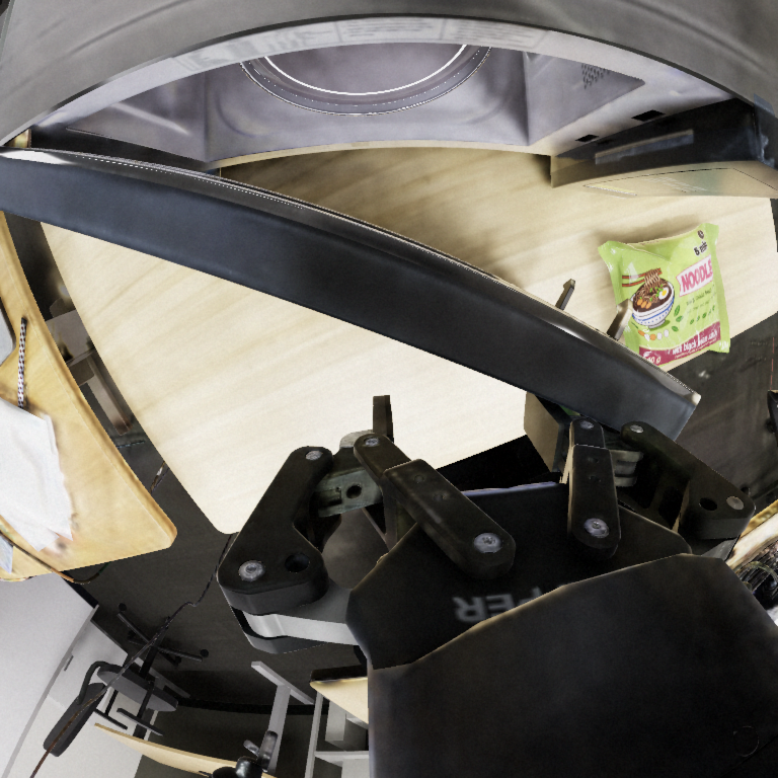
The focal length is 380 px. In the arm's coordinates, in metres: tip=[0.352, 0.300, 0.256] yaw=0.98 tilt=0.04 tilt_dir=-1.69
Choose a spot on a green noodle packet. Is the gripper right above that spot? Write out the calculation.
Green noodle packet: at (692, 289)
Where the gripper would land: (422, 309)
Offset right in the image ~ 0.286 m
Offset up in the image ~ 0.039 m
Image right, in the arm's axes = (cos(yaw), sin(yaw)) = (cos(0.98), sin(0.98)) = (0.557, 0.830)
Image up, in the arm's axes = (-sin(yaw), cos(yaw)) = (-0.830, 0.557)
Move = offset right * image right + offset up * image up = 0.286 * (0.557, 0.830) + 0.039 * (-0.830, 0.557) = (0.127, 0.259) m
Target = tip + move = (0.352, 0.300) + (0.127, 0.259) = (0.479, 0.559) m
Distance to move = sqrt(0.127**2 + 0.259**2) = 0.288 m
Lined up (within 0.02 m)? 0.288 >= 0.02, so no
